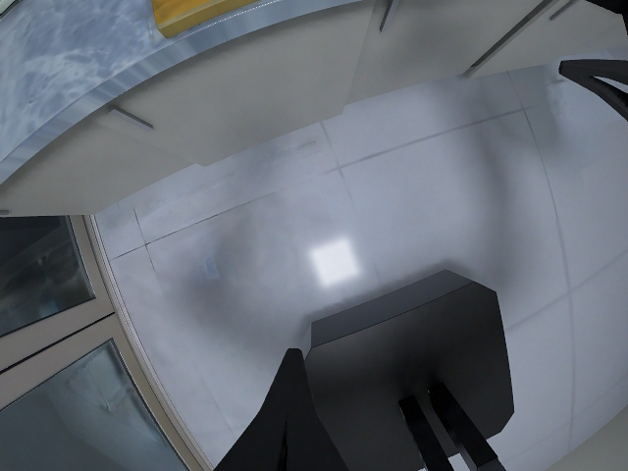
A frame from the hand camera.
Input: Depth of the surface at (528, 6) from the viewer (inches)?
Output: 18.3in
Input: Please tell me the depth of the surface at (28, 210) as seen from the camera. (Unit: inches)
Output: 23.1in
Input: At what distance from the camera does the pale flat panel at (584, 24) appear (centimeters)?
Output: 51.8cm
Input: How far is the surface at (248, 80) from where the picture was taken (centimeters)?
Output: 49.7cm
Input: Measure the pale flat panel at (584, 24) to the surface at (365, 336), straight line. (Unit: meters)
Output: 1.101m
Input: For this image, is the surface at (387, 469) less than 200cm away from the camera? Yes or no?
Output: Yes
